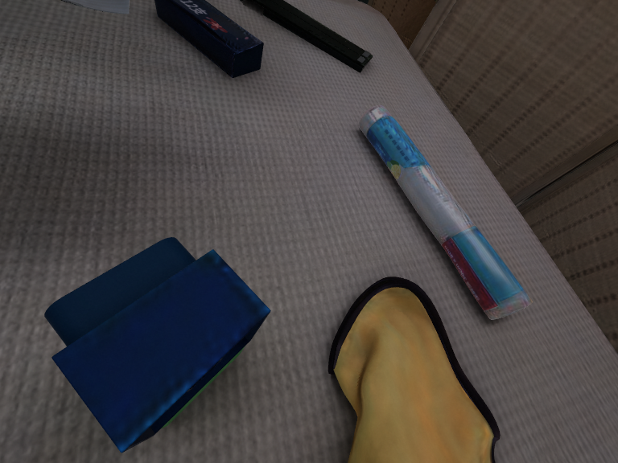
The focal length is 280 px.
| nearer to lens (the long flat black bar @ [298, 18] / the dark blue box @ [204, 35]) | the dark blue box |
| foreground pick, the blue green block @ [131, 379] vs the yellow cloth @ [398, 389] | the blue green block |
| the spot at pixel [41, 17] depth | 34.5 centimetres |
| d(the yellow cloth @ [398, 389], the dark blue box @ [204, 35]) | 47.5 centimetres |
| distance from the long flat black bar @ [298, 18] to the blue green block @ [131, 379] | 63.4 centimetres |
